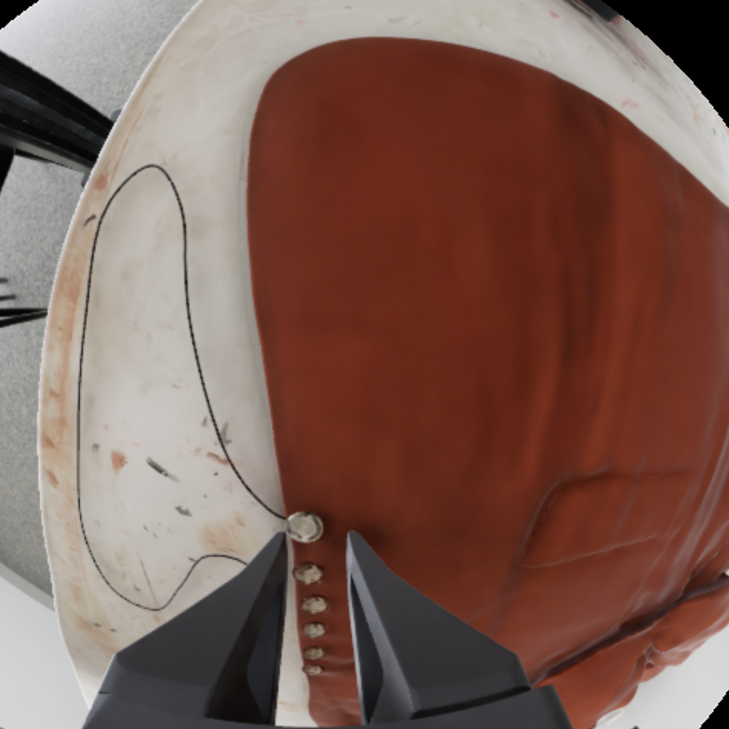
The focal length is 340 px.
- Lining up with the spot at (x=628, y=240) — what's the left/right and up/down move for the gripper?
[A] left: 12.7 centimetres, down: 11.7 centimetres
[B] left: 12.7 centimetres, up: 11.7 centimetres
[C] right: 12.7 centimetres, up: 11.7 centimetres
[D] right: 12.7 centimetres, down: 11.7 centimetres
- C
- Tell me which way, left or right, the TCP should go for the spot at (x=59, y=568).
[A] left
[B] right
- A
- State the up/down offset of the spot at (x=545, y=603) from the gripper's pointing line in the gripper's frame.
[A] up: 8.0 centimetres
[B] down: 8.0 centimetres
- B
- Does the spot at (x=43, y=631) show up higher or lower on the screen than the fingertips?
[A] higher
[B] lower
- B
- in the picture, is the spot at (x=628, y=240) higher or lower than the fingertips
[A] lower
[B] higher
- B
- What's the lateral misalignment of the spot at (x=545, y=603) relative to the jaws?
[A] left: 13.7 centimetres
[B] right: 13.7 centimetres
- B
